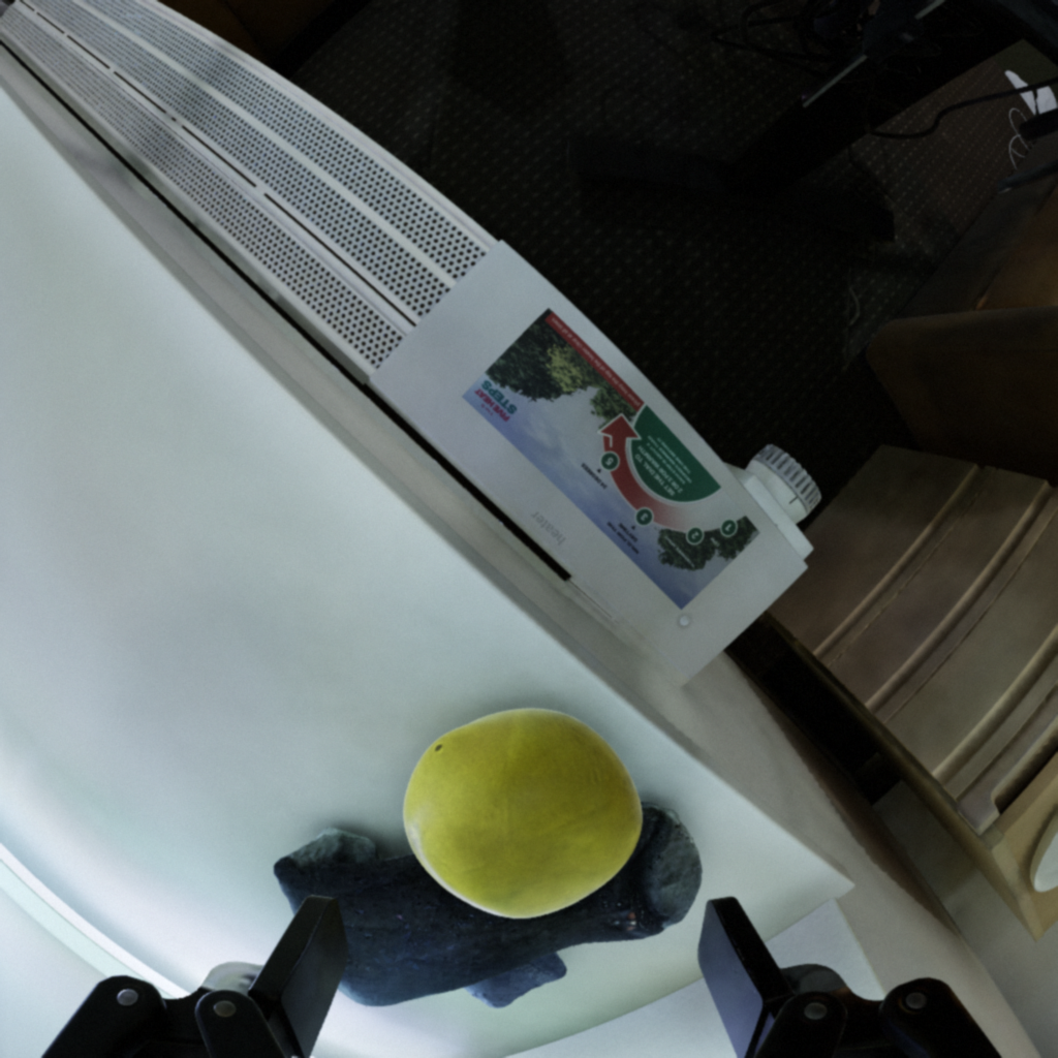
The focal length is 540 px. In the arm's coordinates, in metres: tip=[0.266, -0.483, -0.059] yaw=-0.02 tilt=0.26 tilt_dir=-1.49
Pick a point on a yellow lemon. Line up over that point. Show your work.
Yellow lemon: at (543, 804)
Going straight down, the gripper lands at: (522, 871)
Gap right in the picture: about 0.007 m
Gap up in the picture: about 0.018 m
Picture right, in the arm's axes = (cos(yaw), sin(yaw)) = (cos(-0.02), sin(-0.02)) = (1.000, -0.020)
Picture up, in the arm's axes = (-sin(yaw), cos(yaw)) = (0.020, 1.000)
Move = gap right * picture right + gap up * picture up = 0.007 * (1.000, -0.020) + 0.018 * (0.020, 1.000) = (0.007, 0.018) m
Goal = tip + move = (0.266, -0.483) + (0.007, 0.018) = (0.273, -0.465) m
Length of the move = sqrt(0.007^2 + 0.018^2) = 0.019 m
Already lined up (within 0.02 m)? 0.019 < 0.02, so yes
